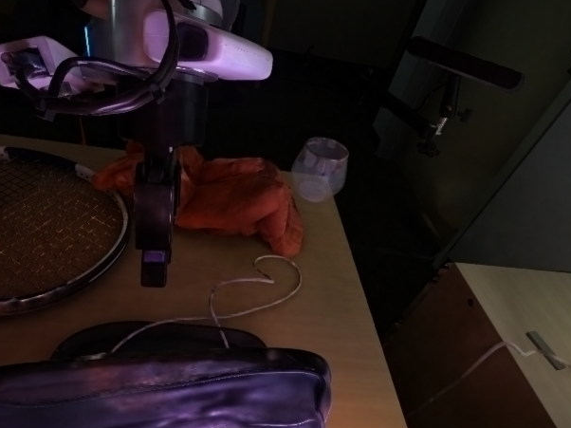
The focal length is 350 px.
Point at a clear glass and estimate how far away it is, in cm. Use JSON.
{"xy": [322, 158], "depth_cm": 57.7}
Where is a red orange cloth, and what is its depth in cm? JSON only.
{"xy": [255, 195], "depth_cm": 47.1}
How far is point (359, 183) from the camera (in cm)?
214.7
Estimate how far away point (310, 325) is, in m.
0.455
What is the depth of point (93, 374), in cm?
20.0
